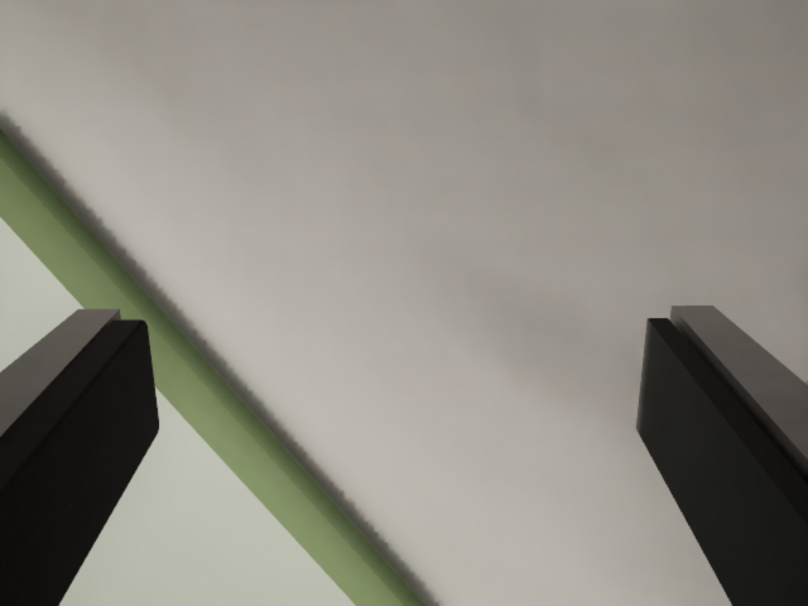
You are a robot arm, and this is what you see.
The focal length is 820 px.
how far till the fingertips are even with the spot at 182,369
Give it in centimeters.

That'd be 4.9cm.

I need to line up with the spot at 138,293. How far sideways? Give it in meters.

Around 0.043m left.

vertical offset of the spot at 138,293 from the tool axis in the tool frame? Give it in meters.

It's 0.010m down.

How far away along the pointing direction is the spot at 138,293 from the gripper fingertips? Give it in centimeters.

5.3cm ahead.

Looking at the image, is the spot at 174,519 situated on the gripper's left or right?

Left, as far as I can tell.

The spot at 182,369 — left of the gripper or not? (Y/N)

Y

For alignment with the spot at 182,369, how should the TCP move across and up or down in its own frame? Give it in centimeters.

Move the gripper 3.6cm left and 2.2cm down.

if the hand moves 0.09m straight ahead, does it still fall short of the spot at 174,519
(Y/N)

N

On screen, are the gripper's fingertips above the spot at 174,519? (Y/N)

Y.

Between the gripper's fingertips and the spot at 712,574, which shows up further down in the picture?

The spot at 712,574 is further down in the picture.

